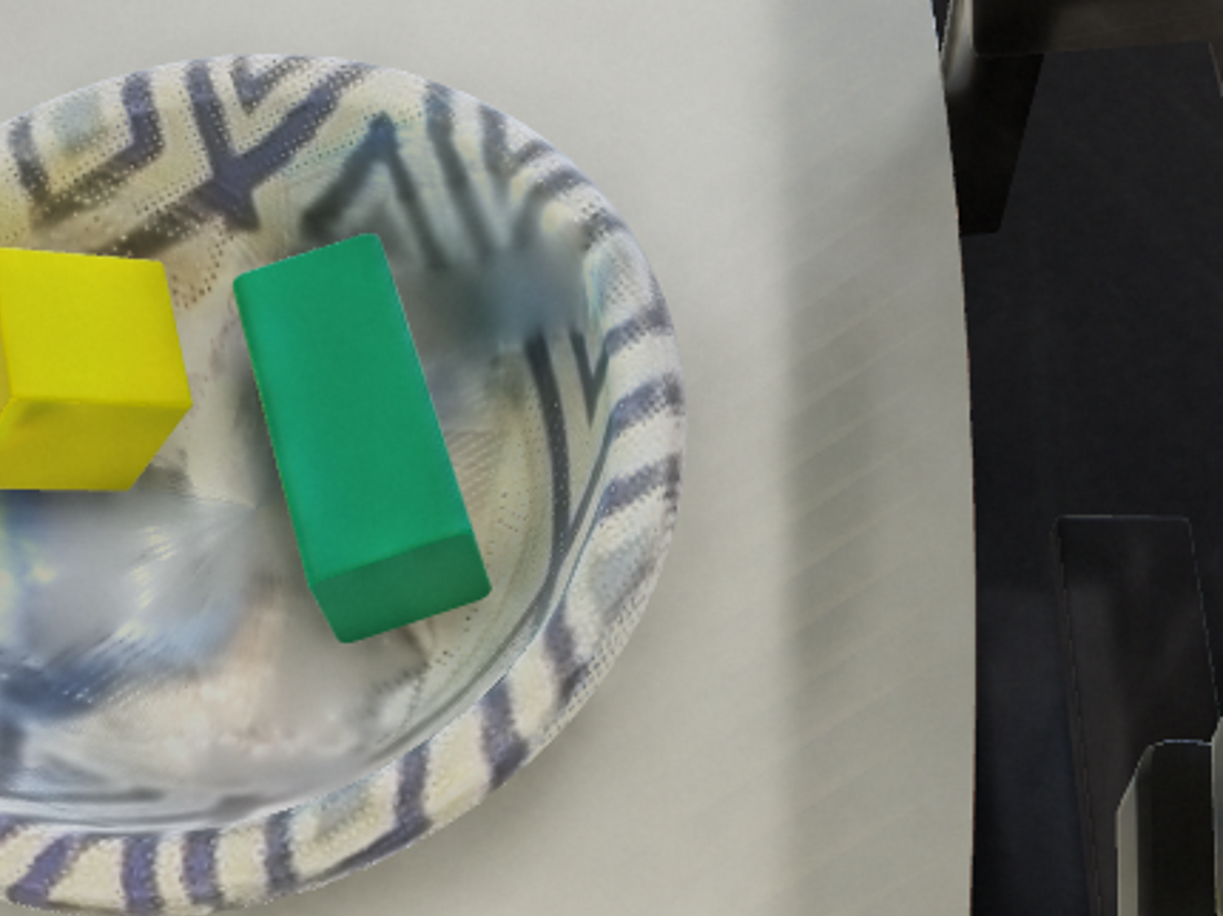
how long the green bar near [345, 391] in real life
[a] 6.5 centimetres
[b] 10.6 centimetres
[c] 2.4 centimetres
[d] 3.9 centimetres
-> a
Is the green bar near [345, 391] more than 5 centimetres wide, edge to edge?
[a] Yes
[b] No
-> b
